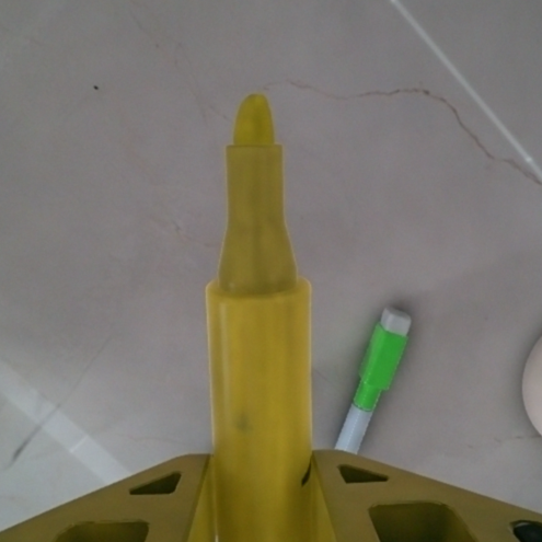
What is the depth value of the yellow pen near (x=269, y=461) (millimetres)? Just the number.
83

Let me know whether point (x=157, y=204) is farther from the camera than 120 mm. Answer yes or no.
Yes

What's the range from the camera to the light green pen cap near (x=373, y=370) (millimetres)? Just the number.
239

